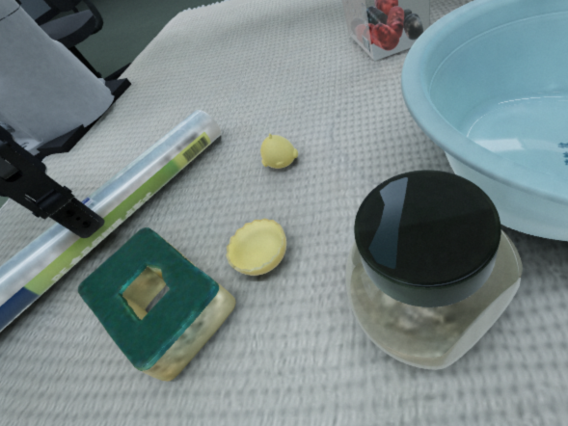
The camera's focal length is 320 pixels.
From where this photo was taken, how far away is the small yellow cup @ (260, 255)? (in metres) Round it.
0.28
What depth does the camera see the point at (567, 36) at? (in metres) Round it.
0.23
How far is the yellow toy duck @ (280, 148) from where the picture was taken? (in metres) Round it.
0.32
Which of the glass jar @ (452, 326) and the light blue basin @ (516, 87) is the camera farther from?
light blue basin
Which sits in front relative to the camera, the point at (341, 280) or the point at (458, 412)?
point at (458, 412)
